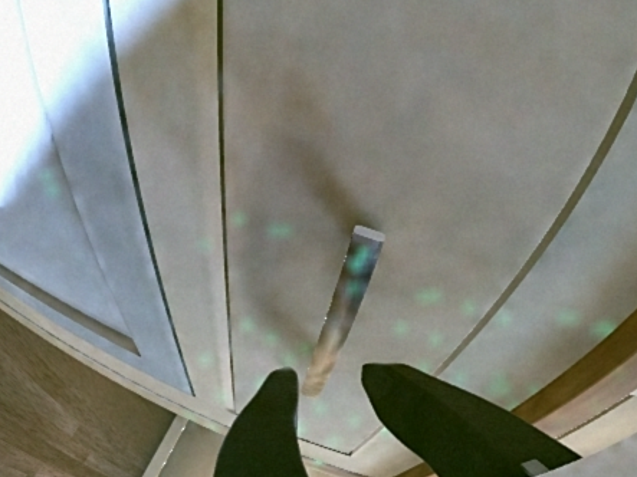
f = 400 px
> In this image, which is closer: pixel (508, 52) or pixel (74, 359)?
pixel (508, 52)
> Can you tell if pixel (587, 394) is more than 0.29 m away from the camera? Answer yes or no.
no
> Estimate the true distance between pixel (72, 352) and pixel (584, 286). (Unit: meters)
0.54 m
> Depth-wise, pixel (72, 352) or pixel (548, 117): which comes first?
pixel (548, 117)
> Between pixel (65, 394) and pixel (584, 286), what's closest to the camera?
pixel (584, 286)
> how far is pixel (548, 117) from pixel (74, 359) in real life
(Unit: meters)
1.45 m
